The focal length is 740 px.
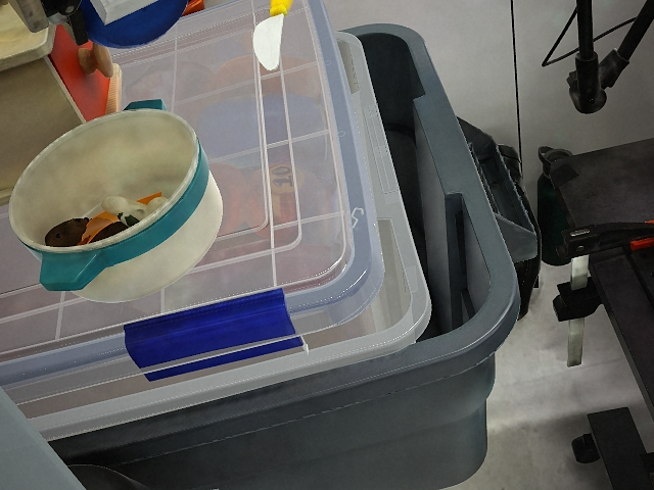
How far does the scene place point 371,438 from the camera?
0.561m

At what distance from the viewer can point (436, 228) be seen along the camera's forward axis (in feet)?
2.168

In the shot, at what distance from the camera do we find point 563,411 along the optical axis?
1.445 m

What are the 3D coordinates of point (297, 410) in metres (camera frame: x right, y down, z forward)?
(-0.019, 0.108, 0.480)

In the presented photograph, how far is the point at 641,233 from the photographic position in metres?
0.755

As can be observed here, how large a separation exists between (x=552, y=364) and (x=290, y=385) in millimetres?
1156

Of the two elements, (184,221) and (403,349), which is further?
(403,349)

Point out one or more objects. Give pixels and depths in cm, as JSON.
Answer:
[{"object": "white bowl", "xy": [146, 138], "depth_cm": 51.0}, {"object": "knife", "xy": [264, 35], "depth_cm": 63.1}]

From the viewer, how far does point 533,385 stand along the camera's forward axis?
4.914ft

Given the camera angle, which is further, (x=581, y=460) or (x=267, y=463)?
(x=581, y=460)

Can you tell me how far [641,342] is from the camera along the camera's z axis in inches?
27.60

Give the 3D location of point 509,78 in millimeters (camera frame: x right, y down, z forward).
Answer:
(362, -331, 1469)

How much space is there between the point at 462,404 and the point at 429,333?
25.4cm

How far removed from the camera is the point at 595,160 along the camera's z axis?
0.874 meters

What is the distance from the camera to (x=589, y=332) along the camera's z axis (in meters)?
1.551

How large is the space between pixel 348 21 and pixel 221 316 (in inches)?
39.67

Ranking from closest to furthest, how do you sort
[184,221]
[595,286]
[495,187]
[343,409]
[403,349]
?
[184,221] → [403,349] → [343,409] → [595,286] → [495,187]

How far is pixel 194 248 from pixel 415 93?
353 mm
